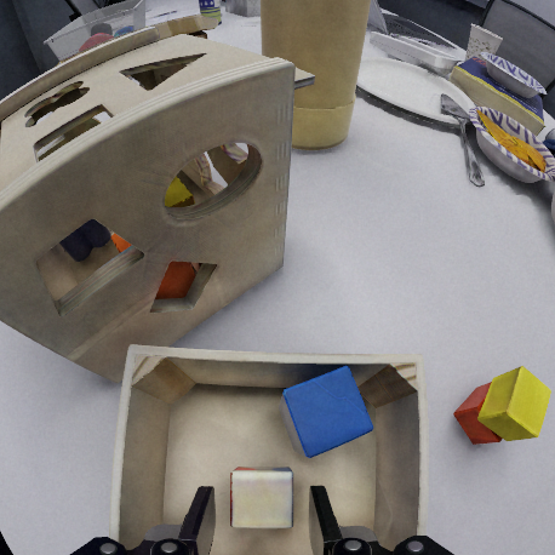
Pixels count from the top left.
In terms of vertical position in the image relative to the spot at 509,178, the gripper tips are further down.
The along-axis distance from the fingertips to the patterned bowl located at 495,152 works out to 14.5 centimeters.
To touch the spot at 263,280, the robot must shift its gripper 0.1 centimeters right, 10.4 centimeters up and 9.5 centimeters forward.
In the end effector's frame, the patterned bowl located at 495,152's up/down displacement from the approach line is 27.1 centimeters up.
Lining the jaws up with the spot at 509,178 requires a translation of 30.5 centimeters right and 24.4 centimeters up.
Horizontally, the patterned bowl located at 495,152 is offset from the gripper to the right.
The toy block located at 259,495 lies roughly 0.9 centimeters from the fingertips.
